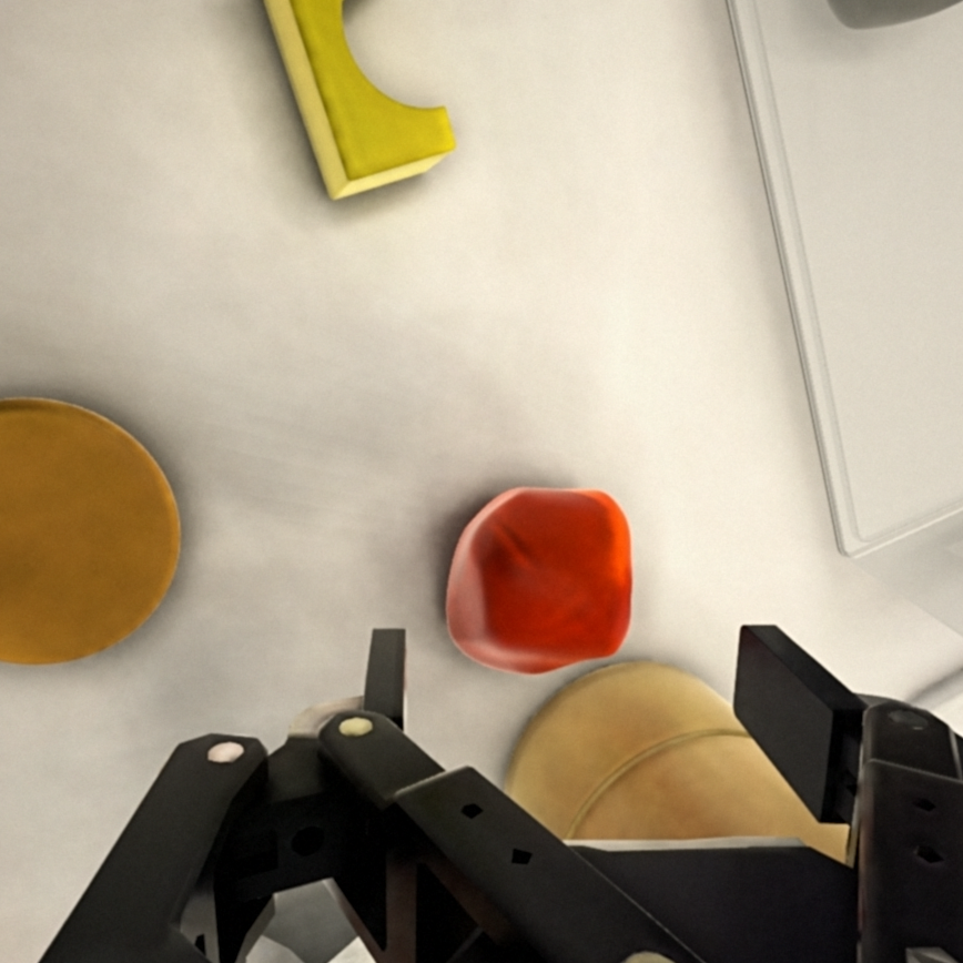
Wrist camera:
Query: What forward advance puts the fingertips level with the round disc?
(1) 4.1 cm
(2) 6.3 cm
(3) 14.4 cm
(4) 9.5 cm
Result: (1) 4.1 cm
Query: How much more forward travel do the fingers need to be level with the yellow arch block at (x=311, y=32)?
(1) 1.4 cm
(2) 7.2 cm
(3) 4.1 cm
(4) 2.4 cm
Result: (3) 4.1 cm
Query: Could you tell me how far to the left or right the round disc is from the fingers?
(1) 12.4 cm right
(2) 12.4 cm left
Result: (2) 12.4 cm left
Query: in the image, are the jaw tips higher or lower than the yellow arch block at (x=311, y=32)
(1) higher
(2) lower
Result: (2) lower
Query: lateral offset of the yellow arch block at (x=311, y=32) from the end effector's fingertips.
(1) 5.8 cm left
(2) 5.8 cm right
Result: (1) 5.8 cm left
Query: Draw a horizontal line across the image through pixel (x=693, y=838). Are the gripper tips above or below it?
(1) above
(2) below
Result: (1) above
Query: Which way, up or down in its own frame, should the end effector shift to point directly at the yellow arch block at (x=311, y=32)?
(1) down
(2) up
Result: (2) up
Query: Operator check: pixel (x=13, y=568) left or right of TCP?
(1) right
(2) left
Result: (2) left
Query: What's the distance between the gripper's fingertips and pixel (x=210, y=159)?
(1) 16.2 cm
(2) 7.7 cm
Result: (1) 16.2 cm
